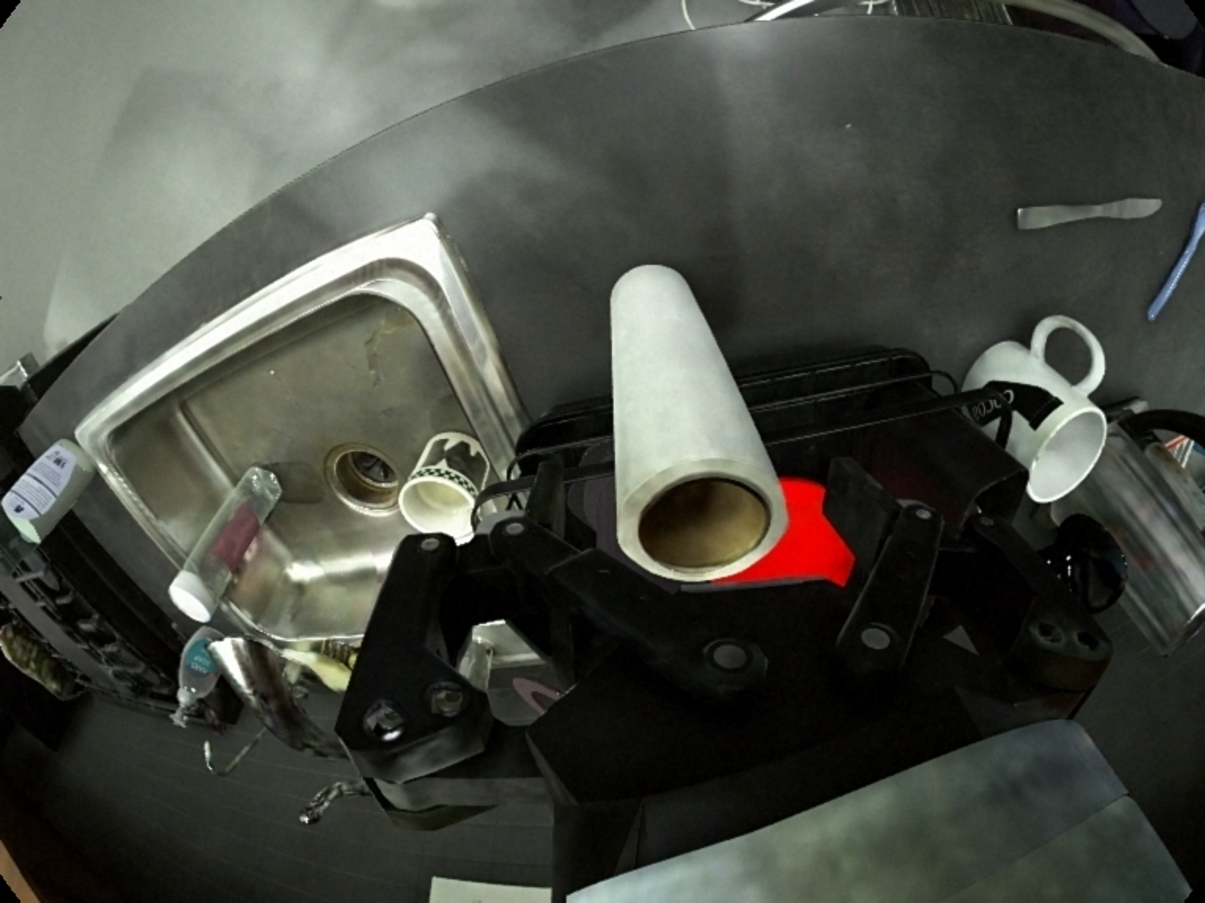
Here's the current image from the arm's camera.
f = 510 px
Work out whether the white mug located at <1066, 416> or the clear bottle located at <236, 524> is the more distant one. the clear bottle
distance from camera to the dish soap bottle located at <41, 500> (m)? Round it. 0.31 meters
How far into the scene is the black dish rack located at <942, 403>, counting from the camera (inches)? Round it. 8 inches
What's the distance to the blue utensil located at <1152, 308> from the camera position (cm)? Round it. 27 centimeters
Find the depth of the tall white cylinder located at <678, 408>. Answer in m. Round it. 0.16 meters
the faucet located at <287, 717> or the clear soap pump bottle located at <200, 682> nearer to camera the faucet
